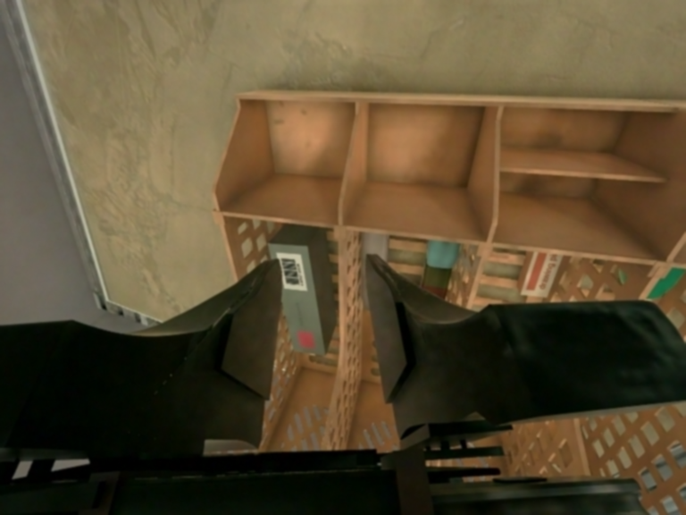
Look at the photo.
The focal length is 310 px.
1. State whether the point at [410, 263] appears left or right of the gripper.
right
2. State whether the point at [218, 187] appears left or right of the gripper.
left
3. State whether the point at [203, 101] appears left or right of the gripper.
left
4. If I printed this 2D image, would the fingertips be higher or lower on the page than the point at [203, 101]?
lower
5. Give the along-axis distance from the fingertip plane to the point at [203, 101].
16.8cm
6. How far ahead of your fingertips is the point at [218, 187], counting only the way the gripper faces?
6.3cm
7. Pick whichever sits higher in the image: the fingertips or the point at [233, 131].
the point at [233, 131]
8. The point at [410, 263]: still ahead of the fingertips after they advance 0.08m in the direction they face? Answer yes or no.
no
